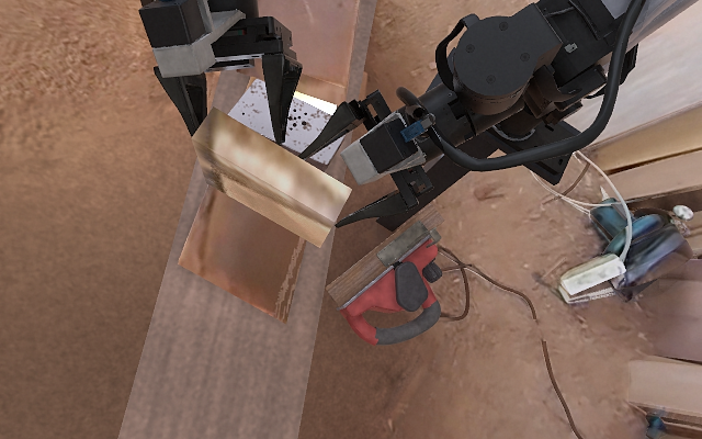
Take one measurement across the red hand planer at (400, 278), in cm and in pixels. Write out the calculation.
Physical size ≈ 21.9 cm
Endpoints: (376, 247), (436, 322)
Size in the image = √((436 − 376)² + (322 − 247)²) = 96 px
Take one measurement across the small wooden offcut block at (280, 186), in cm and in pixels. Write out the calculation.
Physical size ≈ 13.6 cm
Endpoints: (193, 135), (335, 219)
Size in the image = √((335 − 193)² + (219 − 135)²) = 165 px
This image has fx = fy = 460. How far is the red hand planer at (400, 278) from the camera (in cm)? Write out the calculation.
Distance = focal length × physical size / size in the image = 460 × 21.9 / 96 = 104.9 cm
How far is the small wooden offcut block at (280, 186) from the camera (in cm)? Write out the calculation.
Distance = focal length × physical size / size in the image = 460 × 13.6 / 165 = 37.9 cm
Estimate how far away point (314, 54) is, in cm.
57.5
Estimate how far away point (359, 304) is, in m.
1.012
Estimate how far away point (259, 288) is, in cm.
51.0
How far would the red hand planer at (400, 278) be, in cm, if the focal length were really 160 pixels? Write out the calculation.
Distance = focal length × physical size / size in the image = 160 × 21.9 / 96 = 36.5 cm
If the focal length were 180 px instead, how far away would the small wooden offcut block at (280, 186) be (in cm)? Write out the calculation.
Distance = focal length × physical size / size in the image = 180 × 13.6 / 165 = 14.8 cm
